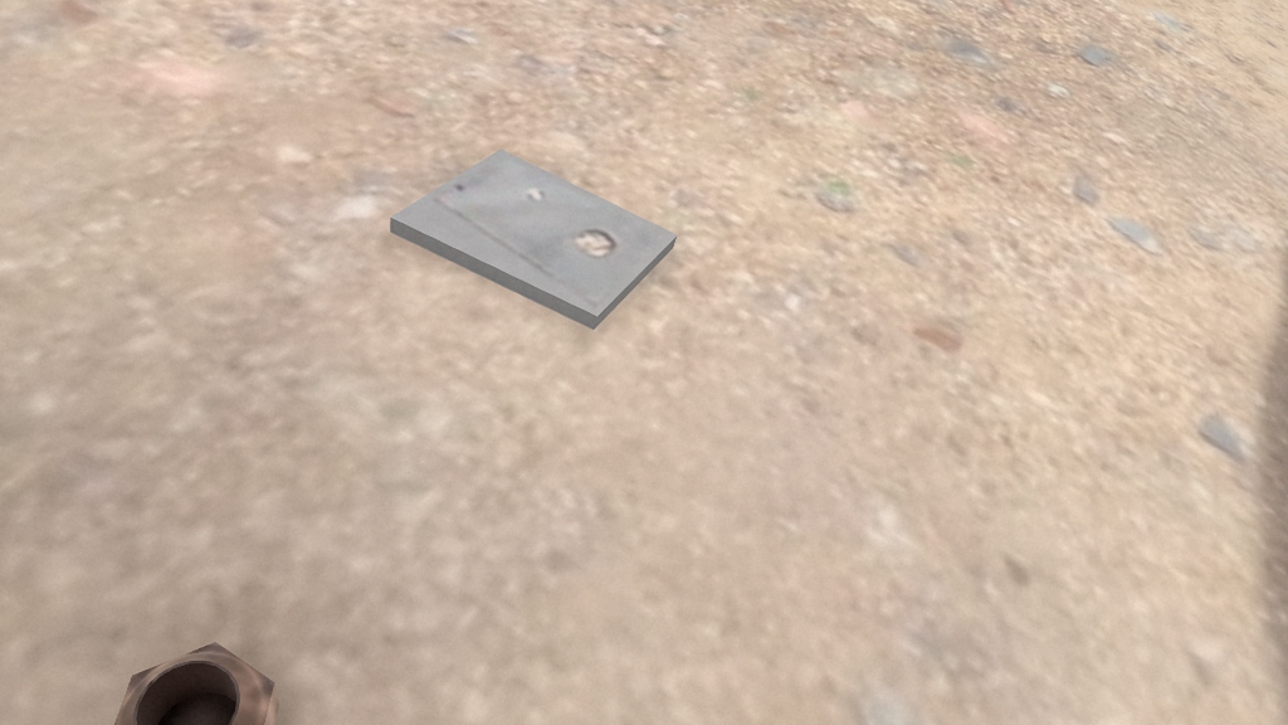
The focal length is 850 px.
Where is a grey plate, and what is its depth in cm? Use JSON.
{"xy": [520, 233], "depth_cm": 21.1}
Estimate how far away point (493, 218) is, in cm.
21.2
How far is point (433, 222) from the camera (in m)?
0.206
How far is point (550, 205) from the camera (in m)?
0.221
